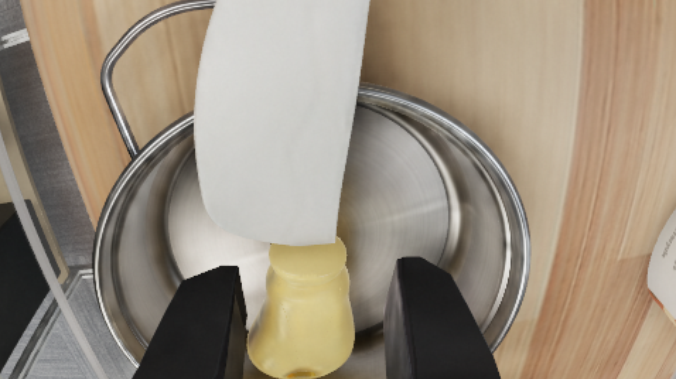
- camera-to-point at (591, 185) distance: 4.5 inches.
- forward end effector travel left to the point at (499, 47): 1.4 inches.
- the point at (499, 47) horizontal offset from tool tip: 1.8 inches to the right.
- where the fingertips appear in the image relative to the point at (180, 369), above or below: Above.
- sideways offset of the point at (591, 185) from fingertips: 3.3 inches to the right.
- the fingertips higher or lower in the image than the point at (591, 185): Lower.
